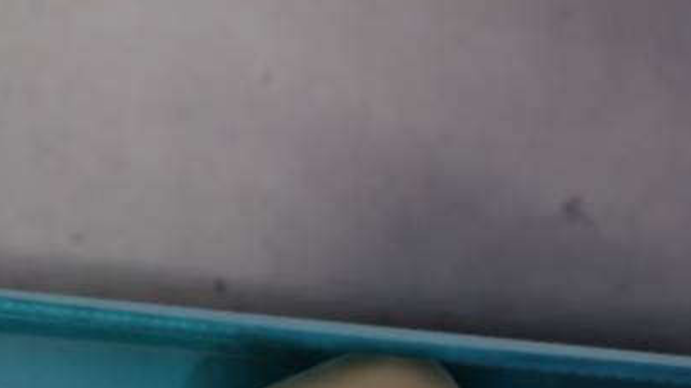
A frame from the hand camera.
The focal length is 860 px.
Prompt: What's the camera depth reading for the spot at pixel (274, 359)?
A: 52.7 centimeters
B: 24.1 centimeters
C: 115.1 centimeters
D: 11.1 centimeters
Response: D

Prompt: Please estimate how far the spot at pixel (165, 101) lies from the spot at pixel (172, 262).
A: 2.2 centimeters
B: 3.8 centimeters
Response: A

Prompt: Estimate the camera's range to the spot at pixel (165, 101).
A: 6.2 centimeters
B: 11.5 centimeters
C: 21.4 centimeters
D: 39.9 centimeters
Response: B

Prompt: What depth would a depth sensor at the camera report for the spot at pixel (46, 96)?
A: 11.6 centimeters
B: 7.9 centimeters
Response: A

